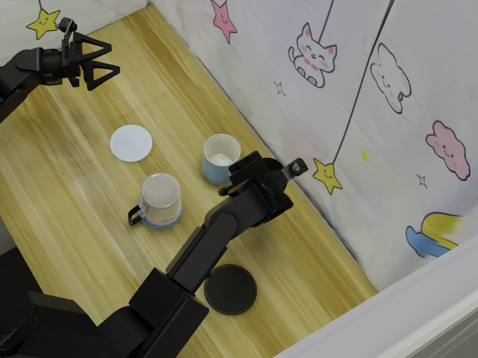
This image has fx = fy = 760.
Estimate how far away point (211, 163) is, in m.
1.628
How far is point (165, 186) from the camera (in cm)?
159.6
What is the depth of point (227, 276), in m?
1.596
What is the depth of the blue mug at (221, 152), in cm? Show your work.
True size ≈ 11.8 cm
Edges: (216, 183), (225, 133)
Apparent size = √((225 - 216)² + (183 - 133)²) = 51 px
Distance = focal length × true size / apparent size = 760 × 11.8 / 51 = 175.8 cm
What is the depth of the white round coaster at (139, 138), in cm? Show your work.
True size ≈ 10.0 cm
Edges: (109, 143), (152, 143)
Apparent size = 152 - 109 = 43 px
Distance = focal length × true size / apparent size = 760 × 10.0 / 43 = 176.7 cm
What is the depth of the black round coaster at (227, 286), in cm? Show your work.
True size ≈ 11.0 cm
Edges: (204, 289), (257, 289)
Apparent size = 257 - 204 = 53 px
Distance = focal length × true size / apparent size = 760 × 11.0 / 53 = 157.7 cm
